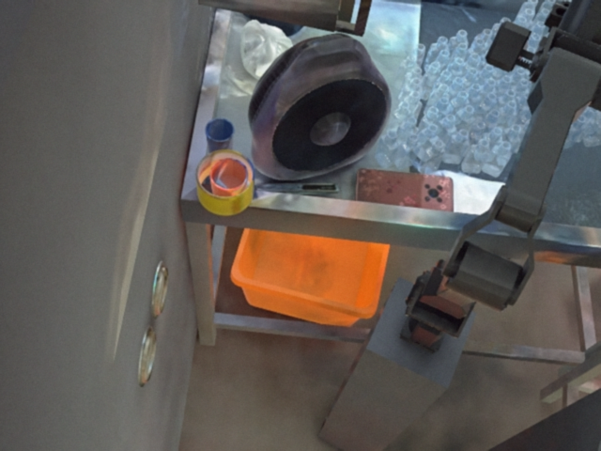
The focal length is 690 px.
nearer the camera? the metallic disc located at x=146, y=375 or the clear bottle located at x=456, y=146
the metallic disc

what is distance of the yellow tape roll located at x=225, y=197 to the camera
roughly 107.7 cm

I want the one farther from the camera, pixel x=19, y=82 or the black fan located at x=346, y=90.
the black fan located at x=346, y=90

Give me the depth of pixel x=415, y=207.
roughly 119.9 cm

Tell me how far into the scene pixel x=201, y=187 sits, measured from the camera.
roughly 108.2 cm

